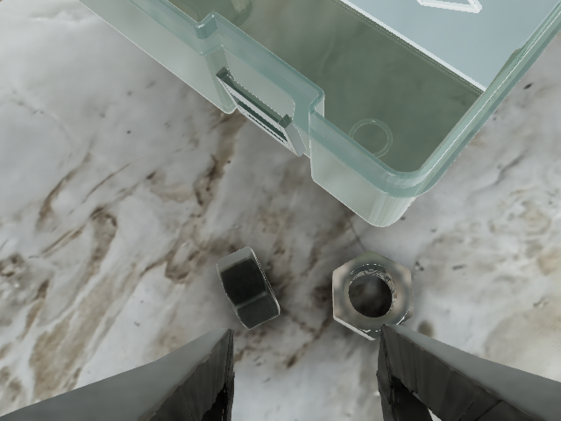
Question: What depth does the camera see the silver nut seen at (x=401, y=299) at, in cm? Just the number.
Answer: 13.8

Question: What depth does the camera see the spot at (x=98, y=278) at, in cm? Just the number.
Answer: 16.1

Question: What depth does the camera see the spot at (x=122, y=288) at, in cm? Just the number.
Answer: 15.9

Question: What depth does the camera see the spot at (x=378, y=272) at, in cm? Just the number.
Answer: 14.5

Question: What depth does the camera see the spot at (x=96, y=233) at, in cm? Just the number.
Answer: 16.6

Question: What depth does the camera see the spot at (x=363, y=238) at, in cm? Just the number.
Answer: 15.7

